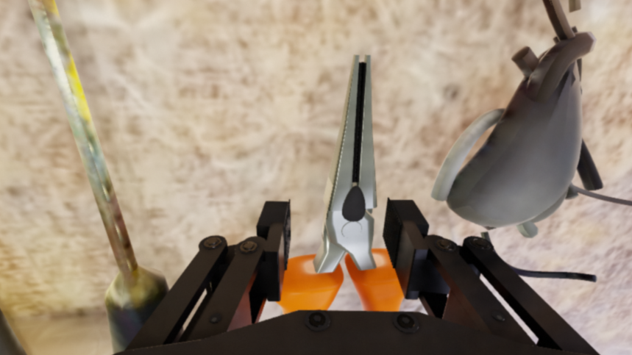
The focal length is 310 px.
- In this picture, the spot at pixel column 628, row 201 is left of the gripper or right?
- Right.
- What's the left-right and up-down distance between where the gripper is pointing and the spot at pixel column 544, row 1?
- 6cm to the right and 7cm up.
